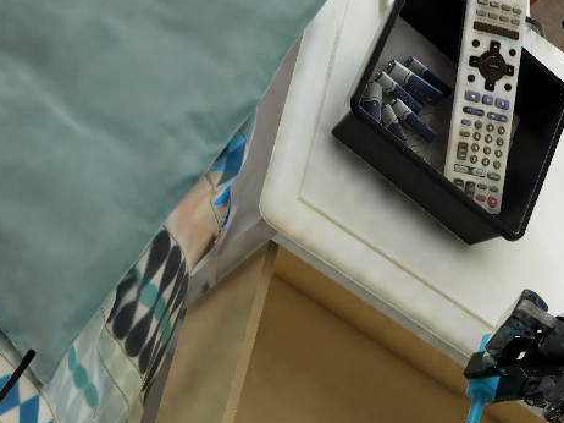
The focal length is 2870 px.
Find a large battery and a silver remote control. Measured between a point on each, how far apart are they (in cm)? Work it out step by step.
Large battery: pixel (419, 87), depth ≈ 219.7 cm
Silver remote control: pixel (477, 93), depth ≈ 218.3 cm
Offset in the image plane ≈ 4.5 cm
Depth offset = 219.7 - 218.3 = 1.4 cm
Distance = sqrt(offset in the image plane^2 + depth offset^2) = sqrt(4.5^2 + 1.4^2) = 4.7 cm
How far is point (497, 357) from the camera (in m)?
2.05
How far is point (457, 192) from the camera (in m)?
2.13
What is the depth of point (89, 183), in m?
1.97
